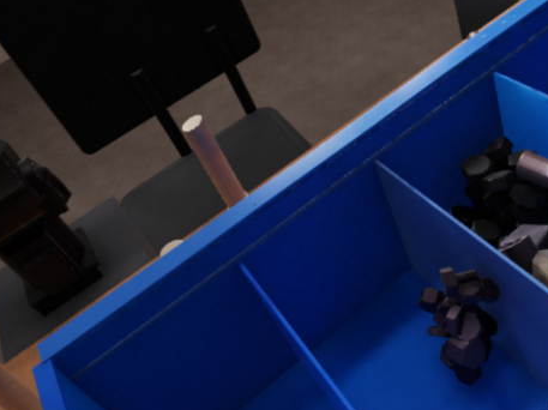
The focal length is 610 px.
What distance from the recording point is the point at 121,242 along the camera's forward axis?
613mm

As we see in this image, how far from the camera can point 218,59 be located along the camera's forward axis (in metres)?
1.123

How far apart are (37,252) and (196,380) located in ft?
0.715

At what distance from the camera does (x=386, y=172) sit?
375mm

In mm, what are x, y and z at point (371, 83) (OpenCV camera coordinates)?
(306, -383, 1868)

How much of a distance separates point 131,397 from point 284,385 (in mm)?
106

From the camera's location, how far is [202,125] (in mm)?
459

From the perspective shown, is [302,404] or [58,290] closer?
[302,404]

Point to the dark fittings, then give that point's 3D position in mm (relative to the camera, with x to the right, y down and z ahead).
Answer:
(461, 323), at (103, 63, 338)

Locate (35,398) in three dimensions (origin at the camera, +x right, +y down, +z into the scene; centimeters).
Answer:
(-15.5, 12.4, 44.5)

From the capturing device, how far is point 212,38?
3.568ft

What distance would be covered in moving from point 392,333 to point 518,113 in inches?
6.86

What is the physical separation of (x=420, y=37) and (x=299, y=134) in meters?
1.029

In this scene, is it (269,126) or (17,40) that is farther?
(269,126)

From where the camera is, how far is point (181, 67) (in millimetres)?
1101

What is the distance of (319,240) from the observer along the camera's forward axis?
0.395 metres

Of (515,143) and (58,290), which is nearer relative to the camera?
(515,143)

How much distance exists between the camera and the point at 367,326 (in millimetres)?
442
